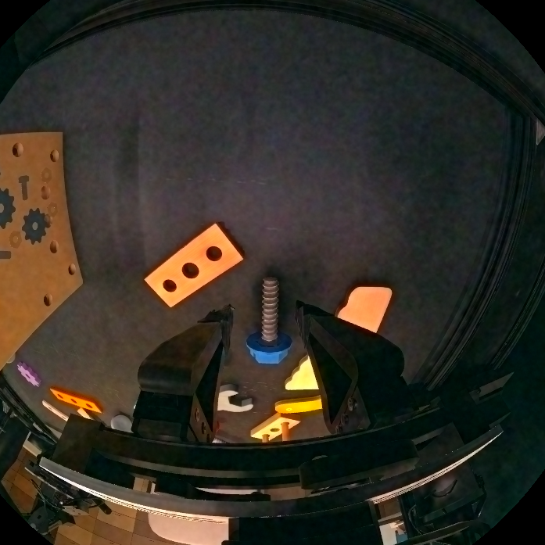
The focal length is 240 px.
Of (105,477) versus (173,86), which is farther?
(173,86)

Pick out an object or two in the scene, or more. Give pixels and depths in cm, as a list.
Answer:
- blue-headed bolt [267,346]: 16.3 cm
- short strip [175,261]: 15.1 cm
- orange strip [89,406]: 25.3 cm

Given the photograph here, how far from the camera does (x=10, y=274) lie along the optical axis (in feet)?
0.257

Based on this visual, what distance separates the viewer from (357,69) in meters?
0.103

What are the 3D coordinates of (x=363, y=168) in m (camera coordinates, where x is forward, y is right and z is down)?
(0.134, 0.058, -0.066)

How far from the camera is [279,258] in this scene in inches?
6.29

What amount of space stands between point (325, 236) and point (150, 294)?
0.137 meters

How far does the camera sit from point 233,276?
164 millimetres

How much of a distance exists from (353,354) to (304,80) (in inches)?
5.72

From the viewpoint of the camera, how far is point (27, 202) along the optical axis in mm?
87

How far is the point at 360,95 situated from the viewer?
112 mm

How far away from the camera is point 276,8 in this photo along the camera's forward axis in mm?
80

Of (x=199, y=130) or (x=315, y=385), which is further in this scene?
(x=315, y=385)

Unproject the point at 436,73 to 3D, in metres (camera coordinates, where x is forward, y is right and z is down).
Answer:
(0.098, 0.121, -0.143)

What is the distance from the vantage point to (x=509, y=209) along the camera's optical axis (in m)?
0.142

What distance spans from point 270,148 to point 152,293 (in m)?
0.135

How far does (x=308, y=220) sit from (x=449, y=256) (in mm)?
134

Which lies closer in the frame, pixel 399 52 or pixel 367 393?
pixel 367 393
